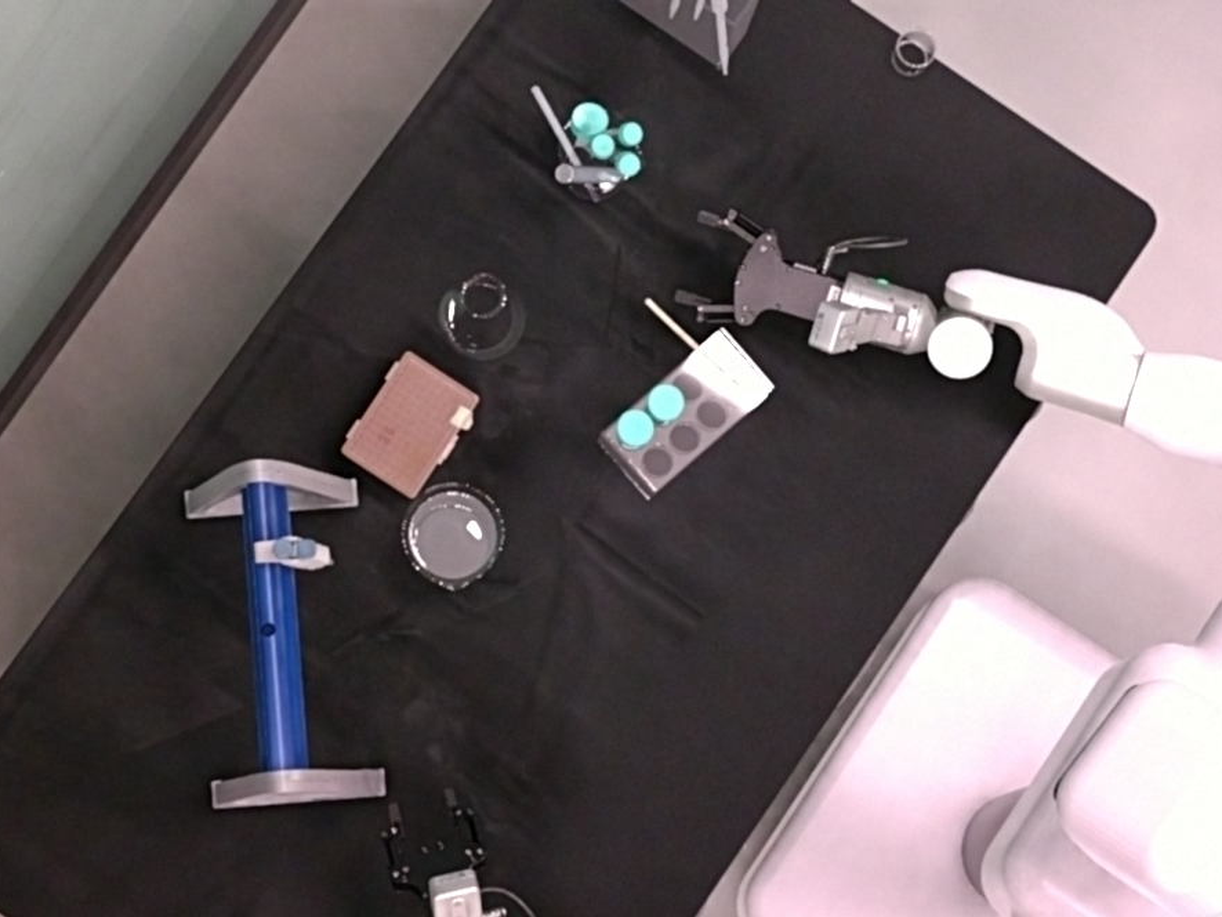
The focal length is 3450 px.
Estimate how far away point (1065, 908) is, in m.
2.78
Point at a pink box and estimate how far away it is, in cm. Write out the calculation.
Location: (395, 420)
Edge pixels: (378, 476), (445, 375)
Apparent span = √((445 − 378)² + (476 − 375)²) = 121 px
Actual span ≈ 11.4 cm
Depth = focal length × actual span / apparent span = 3450 × 11.4 / 121 = 325.0 cm
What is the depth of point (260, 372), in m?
3.29
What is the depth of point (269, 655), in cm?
299.7
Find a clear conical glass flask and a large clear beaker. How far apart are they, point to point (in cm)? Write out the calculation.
Clear conical glass flask: pixel (466, 312), depth ≈ 319.7 cm
Large clear beaker: pixel (450, 515), depth ≈ 319.7 cm
Offset across the image ≈ 18.8 cm
Depth offset = 319.7 − 319.7 = 0.0 cm
Straight-line distance = √(offset across the image² + depth offset²) = √(18.8² + 0.0²) = 18.8 cm
